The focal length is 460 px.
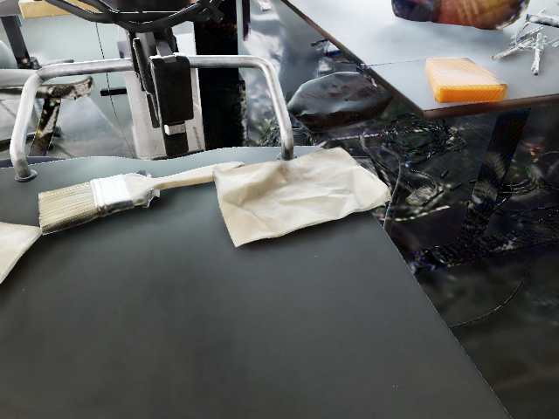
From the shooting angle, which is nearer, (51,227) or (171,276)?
(171,276)

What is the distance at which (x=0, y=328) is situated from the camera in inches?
13.63

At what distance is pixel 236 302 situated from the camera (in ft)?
1.201

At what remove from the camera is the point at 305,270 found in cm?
39.4

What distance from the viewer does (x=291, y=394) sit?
305 millimetres

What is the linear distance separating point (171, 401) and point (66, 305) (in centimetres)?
12.6

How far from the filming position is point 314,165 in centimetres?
50.7

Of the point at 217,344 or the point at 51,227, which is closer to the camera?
the point at 217,344

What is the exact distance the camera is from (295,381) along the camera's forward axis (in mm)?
312

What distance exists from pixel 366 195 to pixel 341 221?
0.037 m

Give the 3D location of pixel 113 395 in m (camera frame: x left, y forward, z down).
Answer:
(0.110, 0.304, 0.124)

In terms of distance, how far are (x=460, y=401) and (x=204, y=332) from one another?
7.21 inches

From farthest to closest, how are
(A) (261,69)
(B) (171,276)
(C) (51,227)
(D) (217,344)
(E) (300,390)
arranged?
(A) (261,69) → (C) (51,227) → (B) (171,276) → (D) (217,344) → (E) (300,390)

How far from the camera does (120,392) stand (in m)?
0.306

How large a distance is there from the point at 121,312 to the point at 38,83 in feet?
1.011

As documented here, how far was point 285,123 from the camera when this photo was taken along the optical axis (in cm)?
50.9

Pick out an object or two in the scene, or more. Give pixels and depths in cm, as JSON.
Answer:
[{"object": "paint brush", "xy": [123, 190], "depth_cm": 45.9}]

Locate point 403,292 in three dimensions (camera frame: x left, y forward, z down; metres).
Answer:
(-0.101, 0.374, 0.068)
